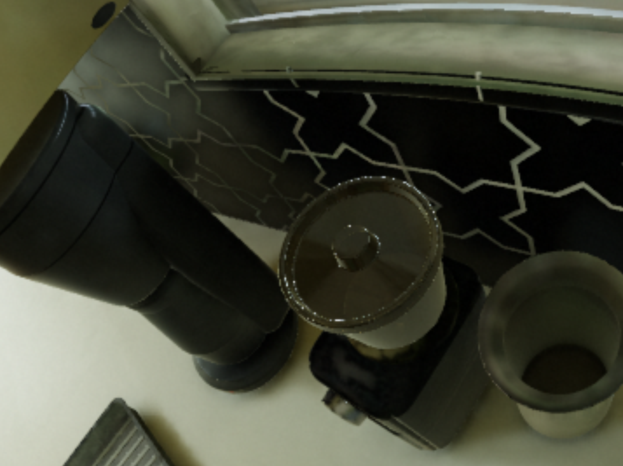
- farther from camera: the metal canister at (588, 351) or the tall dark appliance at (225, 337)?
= tall dark appliance
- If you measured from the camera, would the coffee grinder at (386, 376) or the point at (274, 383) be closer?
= coffee grinder at (386, 376)
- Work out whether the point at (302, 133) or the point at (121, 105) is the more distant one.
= point at (121, 105)
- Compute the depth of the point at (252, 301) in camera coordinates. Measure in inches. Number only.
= 23.8
